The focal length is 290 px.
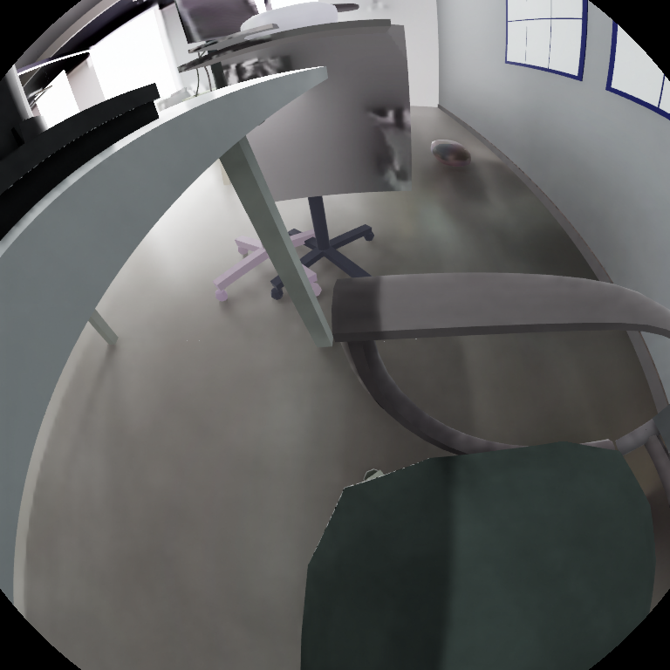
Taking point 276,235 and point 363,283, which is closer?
point 363,283

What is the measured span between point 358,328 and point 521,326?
0.109m

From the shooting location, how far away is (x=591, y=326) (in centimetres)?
15.5

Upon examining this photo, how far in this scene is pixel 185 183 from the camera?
0.257 ft

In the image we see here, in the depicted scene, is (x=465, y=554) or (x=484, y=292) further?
(x=465, y=554)

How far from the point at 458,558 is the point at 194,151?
382 mm

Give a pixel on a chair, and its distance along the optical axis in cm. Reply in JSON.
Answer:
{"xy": [537, 516], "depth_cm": 22.9}

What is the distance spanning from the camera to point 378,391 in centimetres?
26.4

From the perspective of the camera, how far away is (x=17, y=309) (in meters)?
0.029

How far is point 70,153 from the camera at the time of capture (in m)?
0.061

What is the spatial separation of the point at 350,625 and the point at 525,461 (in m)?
0.283

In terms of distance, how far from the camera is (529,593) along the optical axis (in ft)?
0.565

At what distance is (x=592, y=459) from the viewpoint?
25.5 centimetres

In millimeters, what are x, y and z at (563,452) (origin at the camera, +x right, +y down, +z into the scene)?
(301, 155, 277)

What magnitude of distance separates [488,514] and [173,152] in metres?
0.385

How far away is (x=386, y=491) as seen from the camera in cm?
29.8

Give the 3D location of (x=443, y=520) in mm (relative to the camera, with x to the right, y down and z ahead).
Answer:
(119, 203, 256)

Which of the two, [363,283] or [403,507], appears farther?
[403,507]
